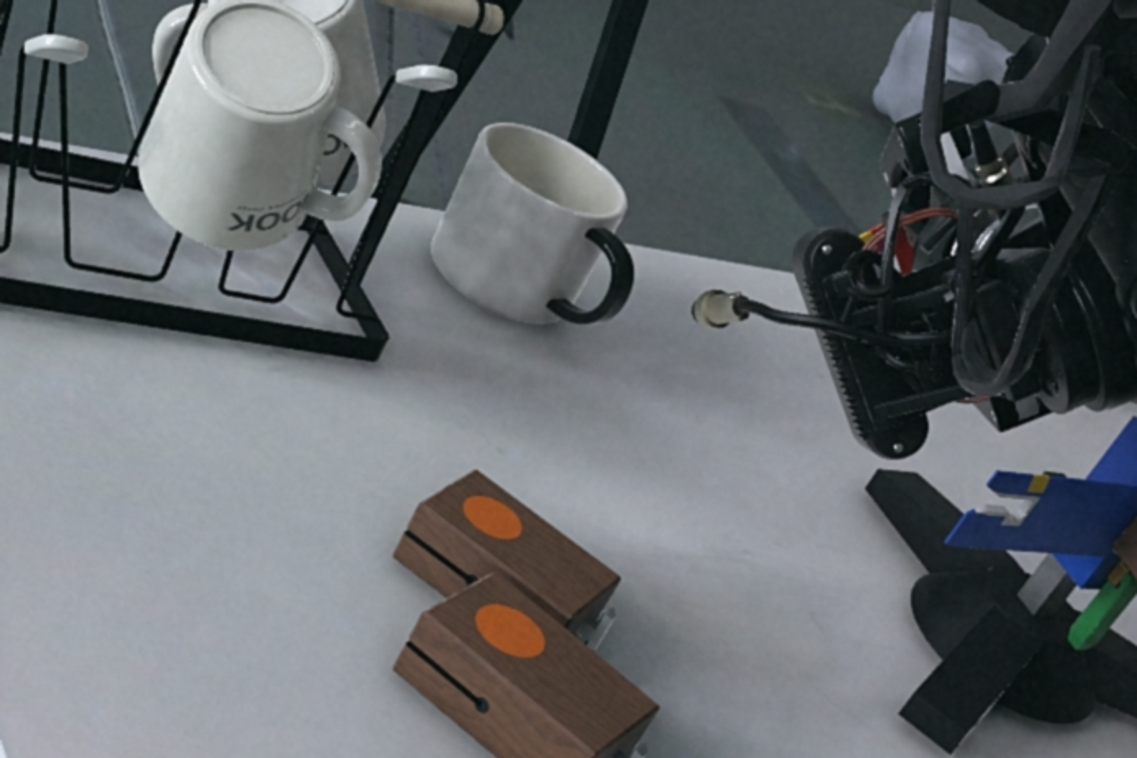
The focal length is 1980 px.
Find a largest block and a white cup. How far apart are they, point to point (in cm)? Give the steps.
Largest block: at (469, 650), depth ≈ 78.5 cm
White cup: at (228, 102), depth ≈ 81.1 cm
Offset in the image plane ≈ 24.6 cm
Depth offset = 81.1 − 78.5 = 2.6 cm
Total distance = √(offset in the image plane² + depth offset²) = √(24.6² + 2.6²) = 24.7 cm
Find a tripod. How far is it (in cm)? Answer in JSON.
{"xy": [1016, 631], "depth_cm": 101.0}
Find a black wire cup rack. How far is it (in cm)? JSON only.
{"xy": [461, 43], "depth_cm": 92.8}
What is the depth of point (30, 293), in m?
0.872
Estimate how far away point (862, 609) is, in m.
1.023
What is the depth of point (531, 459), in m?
0.983
